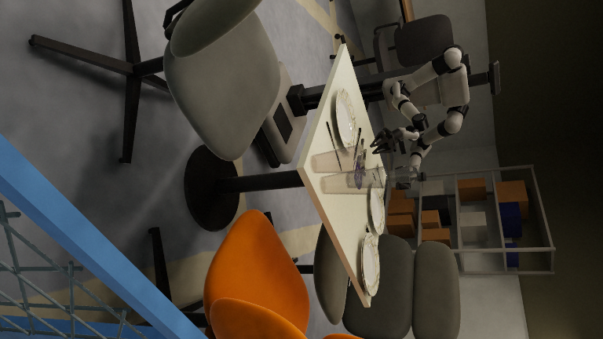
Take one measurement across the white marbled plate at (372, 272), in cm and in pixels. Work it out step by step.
Physical size ~ 25.1 cm
Opposite edges: (370, 233), (370, 295)
Size in pixels = 295 - 233 = 62 px
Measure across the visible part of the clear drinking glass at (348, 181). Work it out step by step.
Physical size ~ 16.1 cm
Opposite edges: (319, 181), (370, 181)
Size in pixels = 370 - 319 = 51 px
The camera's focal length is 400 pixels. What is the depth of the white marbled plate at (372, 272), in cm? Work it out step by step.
Distance = focal length * physical size / size in pixels = 400 * 25.1 / 62 = 161.9 cm
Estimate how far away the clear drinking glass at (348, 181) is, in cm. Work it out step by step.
Distance = focal length * physical size / size in pixels = 400 * 16.1 / 51 = 126.3 cm
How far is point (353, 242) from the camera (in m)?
1.525
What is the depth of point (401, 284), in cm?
217.5
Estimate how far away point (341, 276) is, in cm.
205.3
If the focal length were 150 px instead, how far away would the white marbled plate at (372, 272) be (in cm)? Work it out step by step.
Distance = focal length * physical size / size in pixels = 150 * 25.1 / 62 = 60.7 cm
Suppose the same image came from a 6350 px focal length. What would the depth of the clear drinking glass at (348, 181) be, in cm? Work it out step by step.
Distance = focal length * physical size / size in pixels = 6350 * 16.1 / 51 = 2004.6 cm
